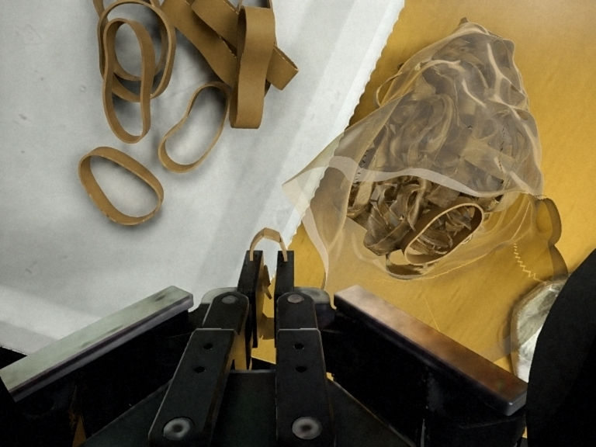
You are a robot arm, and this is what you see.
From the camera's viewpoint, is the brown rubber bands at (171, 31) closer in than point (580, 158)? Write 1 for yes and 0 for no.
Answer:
1
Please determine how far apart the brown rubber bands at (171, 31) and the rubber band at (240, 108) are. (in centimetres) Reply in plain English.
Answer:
Roughly 5.0 cm in a straight line.
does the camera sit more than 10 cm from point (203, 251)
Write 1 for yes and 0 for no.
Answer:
1
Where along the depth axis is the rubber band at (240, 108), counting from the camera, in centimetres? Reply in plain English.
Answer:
Close to 21.2 cm.
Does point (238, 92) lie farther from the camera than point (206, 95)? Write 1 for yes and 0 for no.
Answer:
0
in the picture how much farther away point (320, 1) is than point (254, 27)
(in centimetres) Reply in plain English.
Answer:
3.7 cm.
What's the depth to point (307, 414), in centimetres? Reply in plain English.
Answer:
Looks like 9.6 cm.
